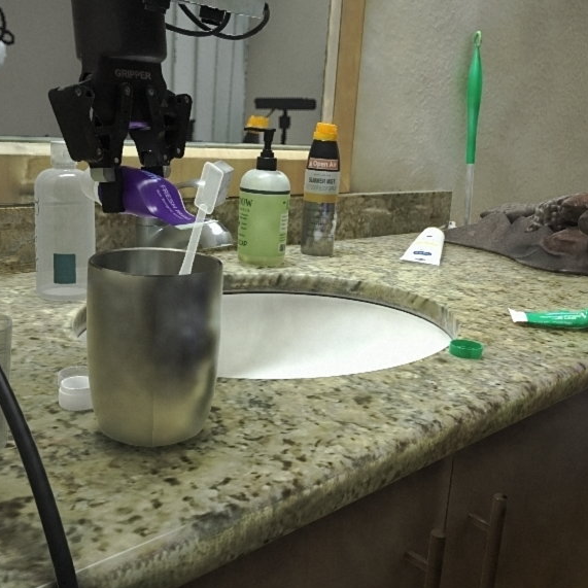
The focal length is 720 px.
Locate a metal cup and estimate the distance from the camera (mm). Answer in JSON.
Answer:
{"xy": [160, 367], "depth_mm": 415}

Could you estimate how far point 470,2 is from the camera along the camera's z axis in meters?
1.36

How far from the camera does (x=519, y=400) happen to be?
578 millimetres

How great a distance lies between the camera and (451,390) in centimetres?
56.5

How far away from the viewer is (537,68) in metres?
1.58

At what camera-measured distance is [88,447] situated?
0.43 m

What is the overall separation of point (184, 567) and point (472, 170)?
3.891 feet

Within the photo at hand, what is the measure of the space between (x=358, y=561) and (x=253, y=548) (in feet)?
0.52

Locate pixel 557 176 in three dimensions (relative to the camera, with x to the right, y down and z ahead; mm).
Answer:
(653, -291, 1763)

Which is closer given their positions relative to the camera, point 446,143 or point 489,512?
point 489,512

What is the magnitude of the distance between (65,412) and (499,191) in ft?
4.27

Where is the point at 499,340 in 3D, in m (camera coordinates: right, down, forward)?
(0.205, 0.046, 0.709)

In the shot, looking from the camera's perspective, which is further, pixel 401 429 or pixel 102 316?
pixel 401 429

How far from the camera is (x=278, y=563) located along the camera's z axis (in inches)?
17.91

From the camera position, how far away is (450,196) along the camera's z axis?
1.42 meters

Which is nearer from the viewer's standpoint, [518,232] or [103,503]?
[103,503]

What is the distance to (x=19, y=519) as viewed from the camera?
0.35 metres

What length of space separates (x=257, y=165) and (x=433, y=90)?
53.6cm

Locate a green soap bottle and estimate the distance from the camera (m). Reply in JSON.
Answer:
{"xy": [264, 249], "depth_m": 0.956}
